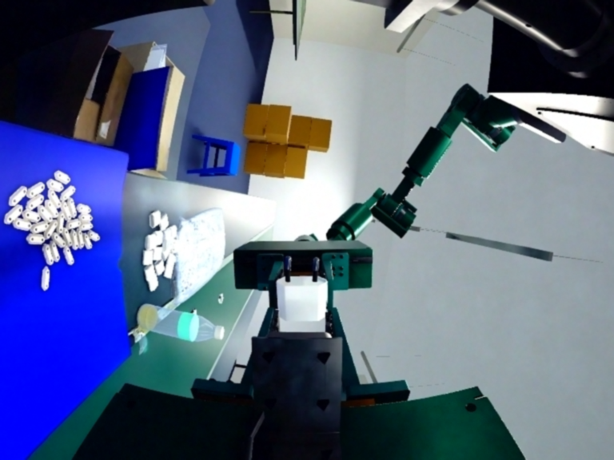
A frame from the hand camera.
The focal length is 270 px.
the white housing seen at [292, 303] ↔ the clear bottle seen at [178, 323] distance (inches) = 17
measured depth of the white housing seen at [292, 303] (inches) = 7
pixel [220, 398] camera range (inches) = 4
